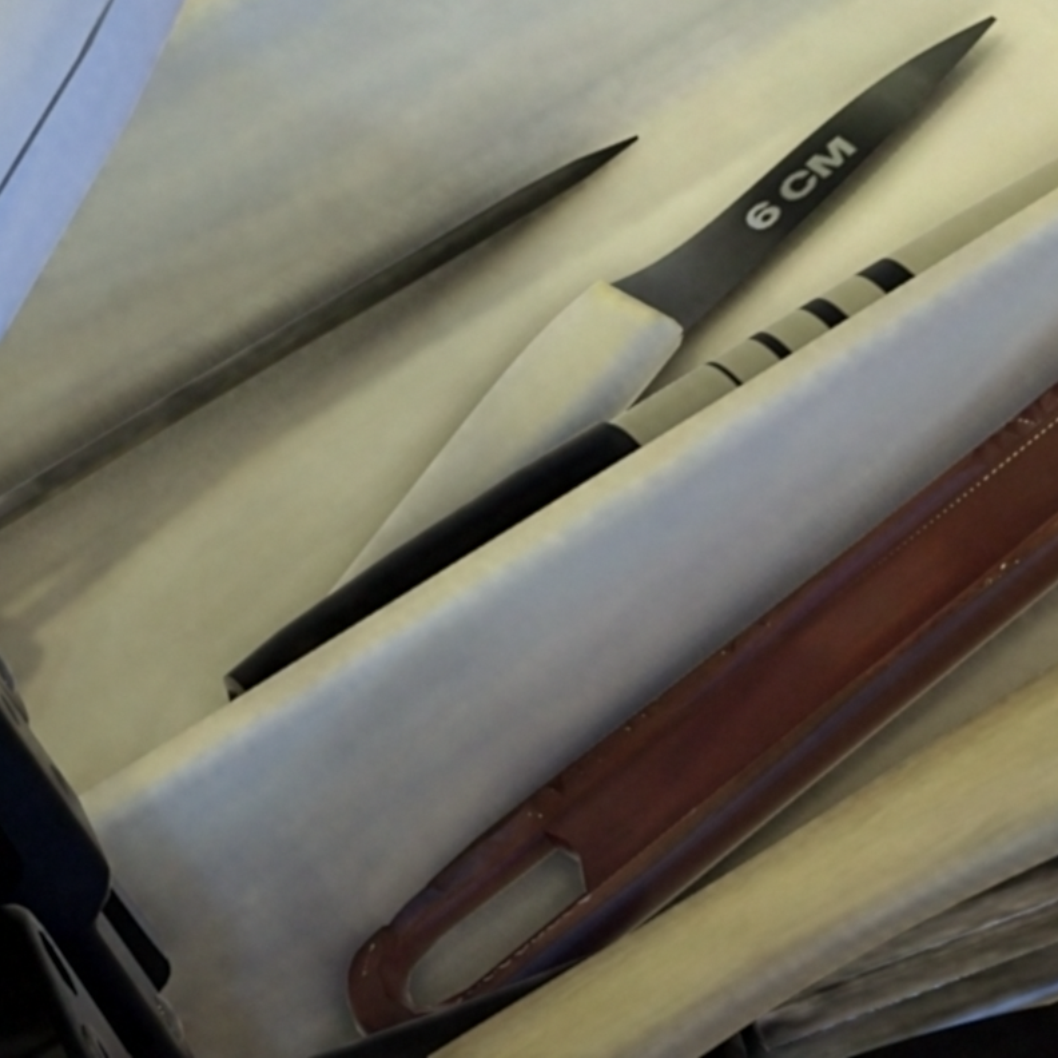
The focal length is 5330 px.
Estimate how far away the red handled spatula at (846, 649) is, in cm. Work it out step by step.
Real size ≈ 1.8 cm
Endpoints: (797, 586), (897, 713)
Apparent size = √((897 - 797)² + (713 - 586)²) = 162 px
Distance from the camera = focal length · real size / apparent size = 5330 · 1.8 / 162 = 59.2 cm
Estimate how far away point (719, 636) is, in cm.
57.2
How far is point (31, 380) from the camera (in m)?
0.626
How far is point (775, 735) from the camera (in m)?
0.559
